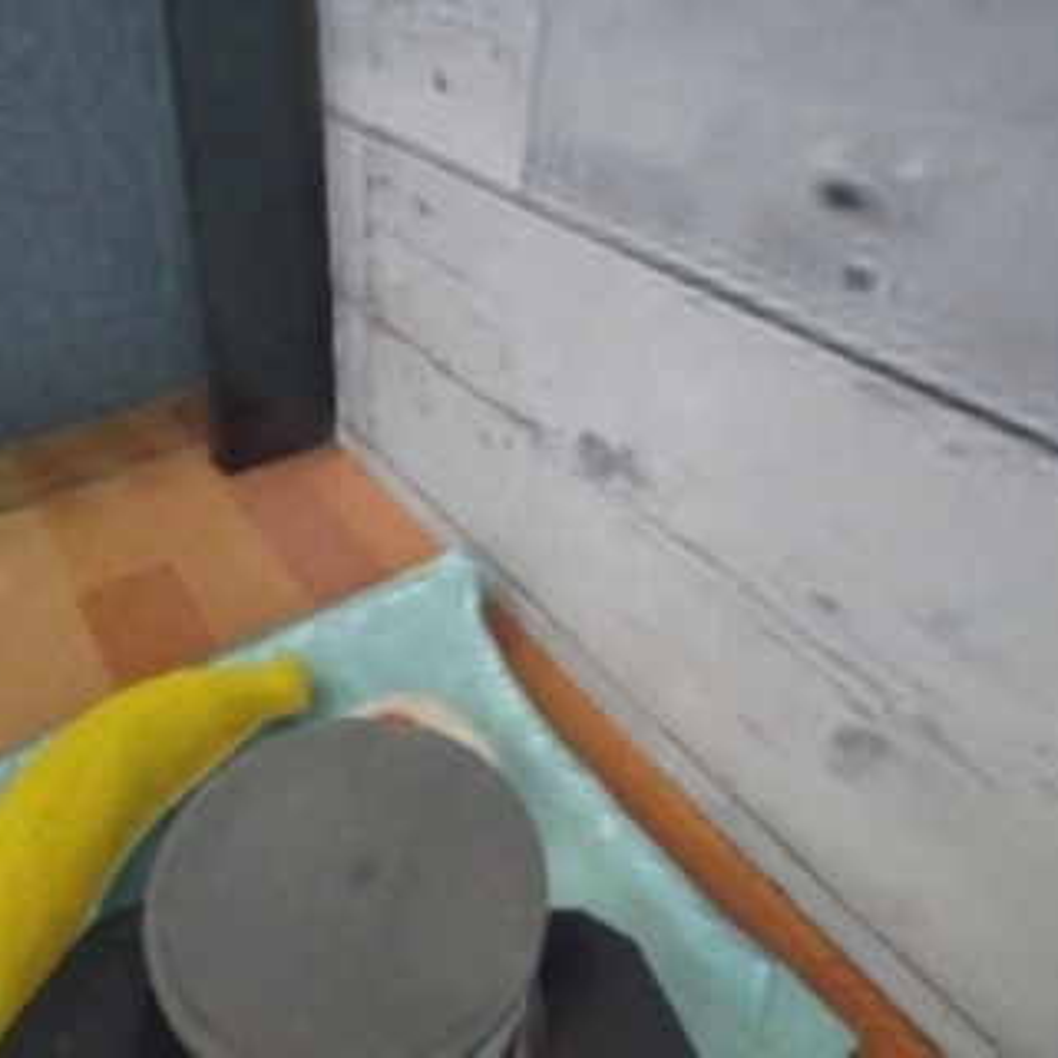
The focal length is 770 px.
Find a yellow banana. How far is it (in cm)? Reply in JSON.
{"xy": [104, 798], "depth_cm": 14.9}
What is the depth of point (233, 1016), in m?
0.071
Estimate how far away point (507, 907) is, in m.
0.079
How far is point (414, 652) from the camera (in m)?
0.206
